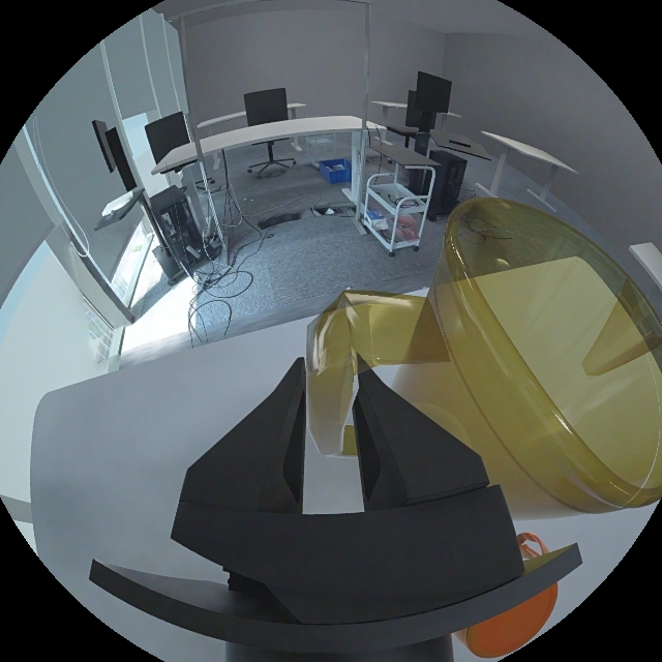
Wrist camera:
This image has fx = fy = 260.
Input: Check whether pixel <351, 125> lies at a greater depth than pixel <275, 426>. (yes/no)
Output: Yes.
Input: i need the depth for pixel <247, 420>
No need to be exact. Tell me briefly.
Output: Roughly 0.06 meters.
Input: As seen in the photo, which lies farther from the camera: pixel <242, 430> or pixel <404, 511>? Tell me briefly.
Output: pixel <242, 430>
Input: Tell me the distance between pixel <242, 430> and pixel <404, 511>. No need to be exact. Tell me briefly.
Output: That's roughly 0.04 meters.
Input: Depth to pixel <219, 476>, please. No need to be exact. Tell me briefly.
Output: Roughly 0.04 meters from the viewpoint.
